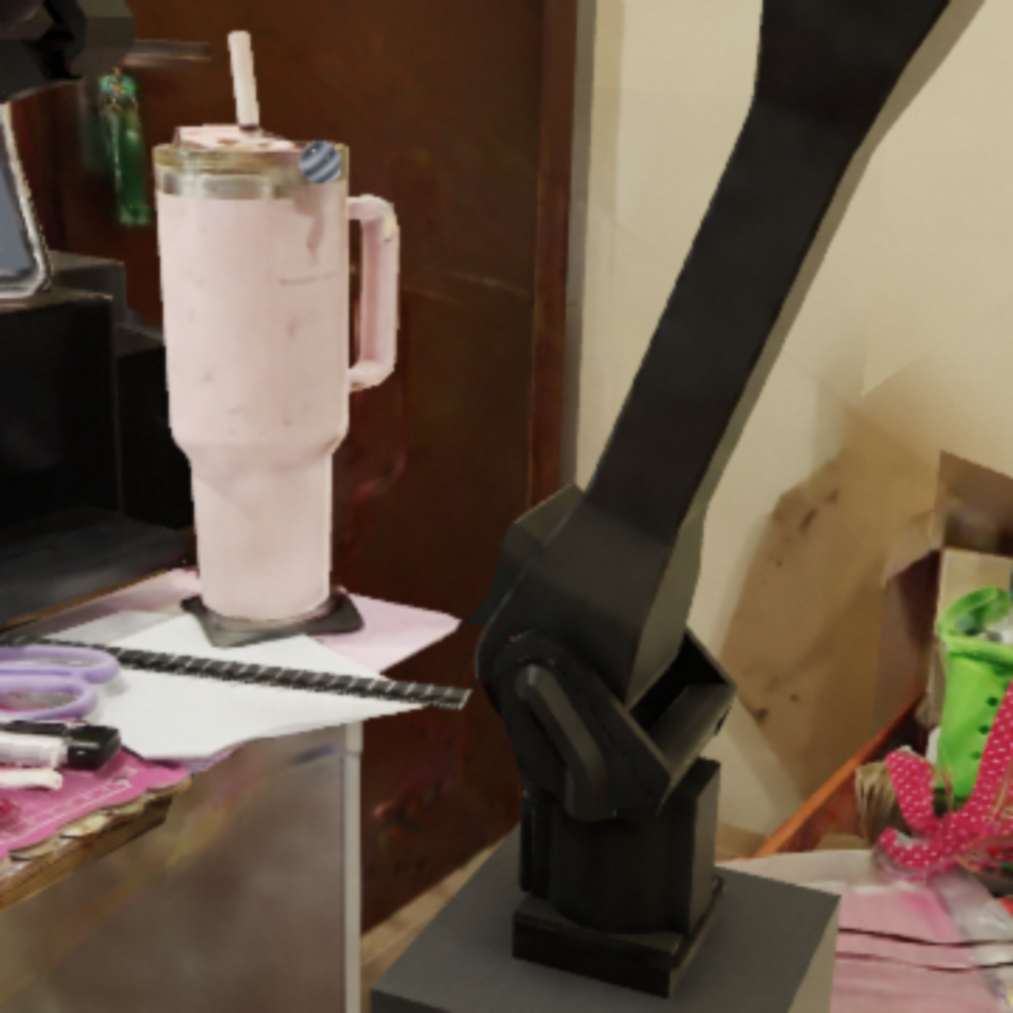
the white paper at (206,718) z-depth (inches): 31
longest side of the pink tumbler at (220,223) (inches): 10
